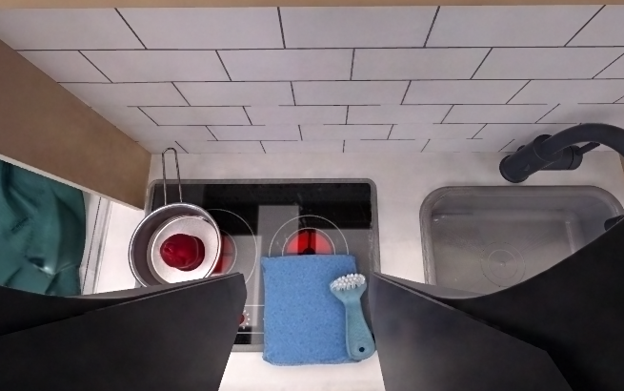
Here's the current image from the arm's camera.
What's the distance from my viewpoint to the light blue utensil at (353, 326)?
The light blue utensil at (353, 326) sits about 34.0 cm away.
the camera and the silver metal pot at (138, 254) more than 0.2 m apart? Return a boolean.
true
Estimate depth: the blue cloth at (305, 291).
The blue cloth at (305, 291) sits about 35.7 cm away.
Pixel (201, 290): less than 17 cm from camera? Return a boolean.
true
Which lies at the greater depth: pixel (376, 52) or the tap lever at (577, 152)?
My answer is the tap lever at (577, 152).
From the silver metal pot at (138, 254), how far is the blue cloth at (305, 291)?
It's about 18.8 cm.
